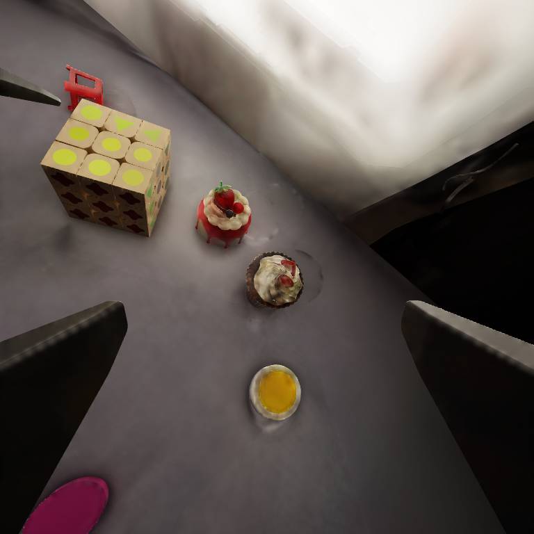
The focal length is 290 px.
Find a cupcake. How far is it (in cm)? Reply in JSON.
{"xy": [284, 289], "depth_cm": 30.8}
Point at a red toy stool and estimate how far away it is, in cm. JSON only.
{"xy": [85, 91], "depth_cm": 36.4}
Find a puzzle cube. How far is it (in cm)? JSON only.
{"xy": [117, 172], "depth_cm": 27.3}
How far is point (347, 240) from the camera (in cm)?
44.4
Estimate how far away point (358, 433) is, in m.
0.339
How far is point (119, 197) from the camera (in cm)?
28.2
